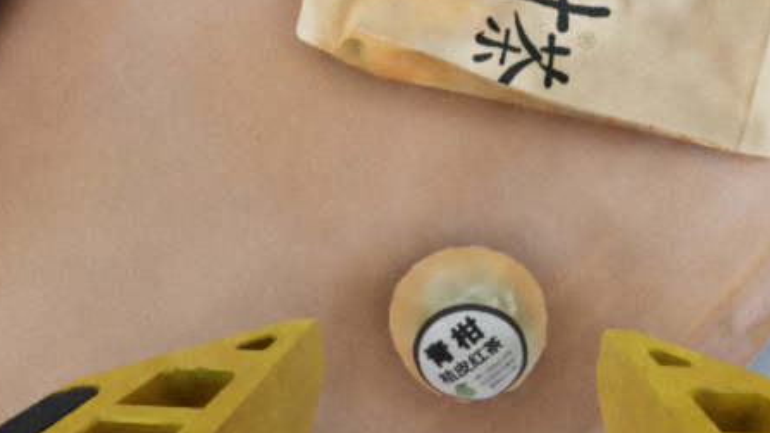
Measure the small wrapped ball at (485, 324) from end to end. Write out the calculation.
Real size ≈ 3.5 cm
Opposite edges: (389, 324), (545, 324)
Size in the image = 545 - 389 = 156 px
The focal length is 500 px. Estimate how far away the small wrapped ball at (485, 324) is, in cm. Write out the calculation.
Depth = focal length · real size / size in the image = 500 · 3.5 / 156 = 11.2 cm
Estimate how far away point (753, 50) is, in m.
0.13
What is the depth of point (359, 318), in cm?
13.7
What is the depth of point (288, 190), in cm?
14.2
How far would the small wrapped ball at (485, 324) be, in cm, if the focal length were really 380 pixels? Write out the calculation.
Depth = focal length · real size / size in the image = 380 · 3.5 / 156 = 8.5 cm
